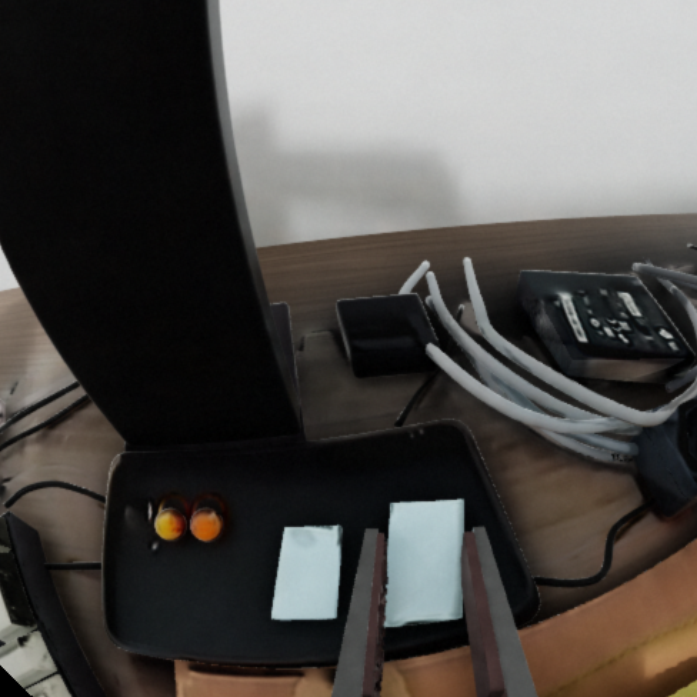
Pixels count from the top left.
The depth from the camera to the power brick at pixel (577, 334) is 0.184 m.
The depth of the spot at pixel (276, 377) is 0.146 m.
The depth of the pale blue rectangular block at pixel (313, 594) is 0.115 m.
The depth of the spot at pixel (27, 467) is 0.171 m.
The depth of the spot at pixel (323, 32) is 0.229 m.
